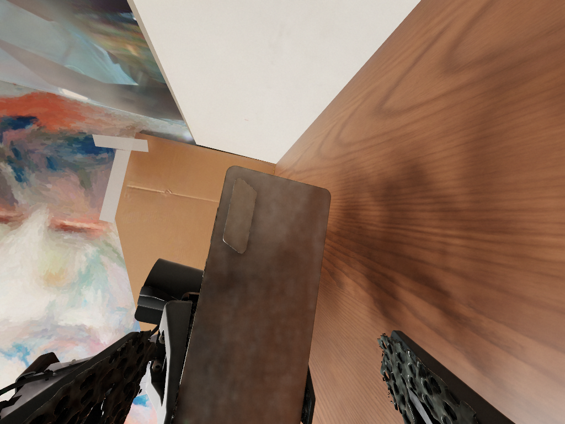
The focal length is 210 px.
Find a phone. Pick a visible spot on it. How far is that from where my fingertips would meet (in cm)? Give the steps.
Where the fingertips would meet: at (267, 334), depth ≈ 8.6 cm
Phone: at (286, 226), depth ≈ 13.9 cm
Forward = object depth - fingertip depth = 13.9 - 8.6 = 5.3 cm
Right of the fingertips ≈ 0.9 cm
Down from the fingertips ≈ -4.0 cm
Total distance = √(forward² + right² + down²) = √(5.3² + 0.9² + (-4.0)²) = 6.7 cm
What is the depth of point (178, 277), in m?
0.25
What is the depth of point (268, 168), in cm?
97.9
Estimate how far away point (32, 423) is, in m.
0.05
